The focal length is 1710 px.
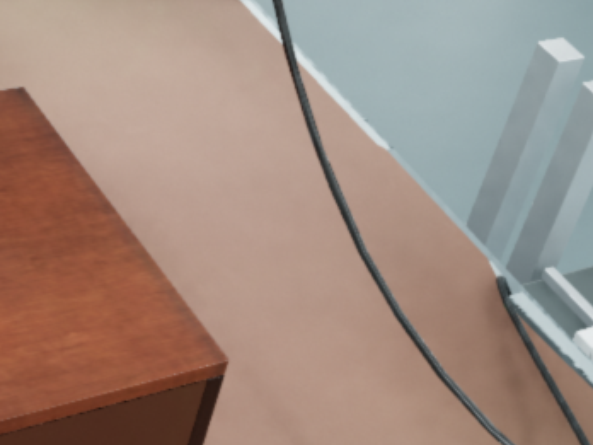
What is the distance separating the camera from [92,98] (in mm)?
1451

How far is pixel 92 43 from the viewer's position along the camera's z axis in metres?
1.516

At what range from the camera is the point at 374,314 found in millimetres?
1321

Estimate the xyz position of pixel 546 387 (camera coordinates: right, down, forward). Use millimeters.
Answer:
(189, 125, 1305)

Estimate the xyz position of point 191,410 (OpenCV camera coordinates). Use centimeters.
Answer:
(-5.7, 10.2, 93.7)

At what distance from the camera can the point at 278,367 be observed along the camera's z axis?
1.248m

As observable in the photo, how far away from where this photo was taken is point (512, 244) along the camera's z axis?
2.755 metres

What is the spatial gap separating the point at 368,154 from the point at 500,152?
0.533 m

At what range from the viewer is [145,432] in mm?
927

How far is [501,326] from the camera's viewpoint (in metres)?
1.349

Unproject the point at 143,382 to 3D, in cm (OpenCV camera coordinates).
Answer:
(-8.0, 8.4, 89.7)

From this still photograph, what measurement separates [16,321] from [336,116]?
658mm

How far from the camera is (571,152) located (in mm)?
1894

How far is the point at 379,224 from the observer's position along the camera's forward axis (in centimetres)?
141.3
